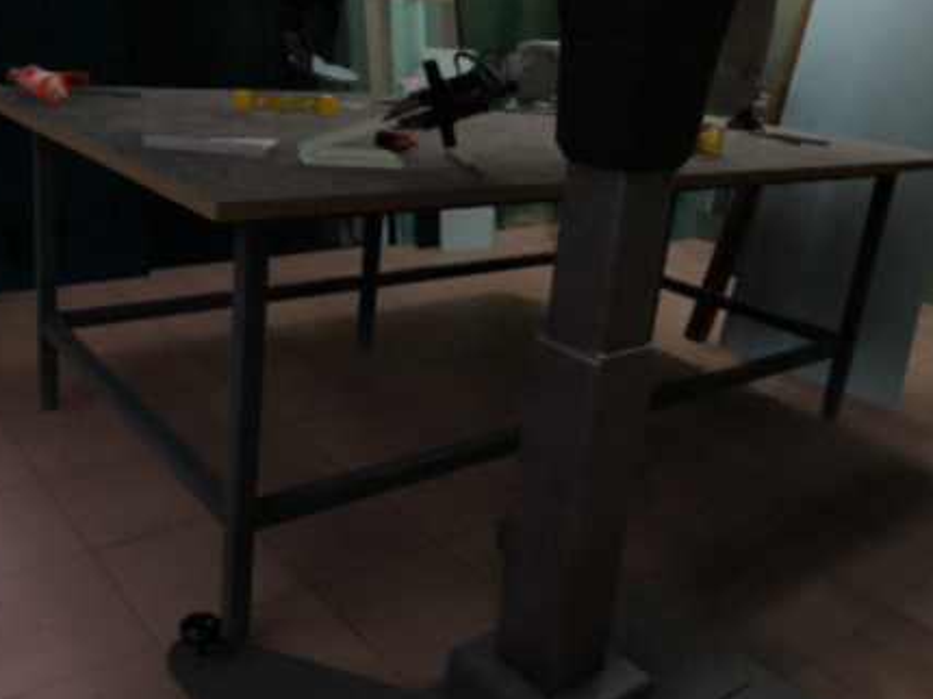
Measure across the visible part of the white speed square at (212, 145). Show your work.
Physical size ≈ 20.1 cm
Edge pixels: (143, 143), (268, 147)
Apparent size = √((268 − 143)² + (147 − 143)²) = 125 px
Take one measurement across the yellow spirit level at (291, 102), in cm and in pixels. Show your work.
Physical size ≈ 23.2 cm
Edge pixels: (234, 99), (335, 105)
Apparent size = √((335 − 234)² + (105 − 99)²) = 101 px
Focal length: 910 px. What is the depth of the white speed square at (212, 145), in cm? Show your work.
Distance from the camera = focal length × physical size ÷ apparent size = 910 × 20.1 ÷ 125 = 146.3 cm
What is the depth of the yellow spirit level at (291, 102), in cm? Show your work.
Distance from the camera = focal length × physical size ÷ apparent size = 910 × 23.2 ÷ 101 = 209.0 cm
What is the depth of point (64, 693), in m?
1.361
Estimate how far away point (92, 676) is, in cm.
140.0
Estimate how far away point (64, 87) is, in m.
1.881
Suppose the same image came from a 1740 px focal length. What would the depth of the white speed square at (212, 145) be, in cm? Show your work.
Distance from the camera = focal length × physical size ÷ apparent size = 1740 × 20.1 ÷ 125 = 279.8 cm
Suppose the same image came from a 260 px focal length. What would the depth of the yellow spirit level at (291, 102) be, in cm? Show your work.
Distance from the camera = focal length × physical size ÷ apparent size = 260 × 23.2 ÷ 101 = 59.7 cm
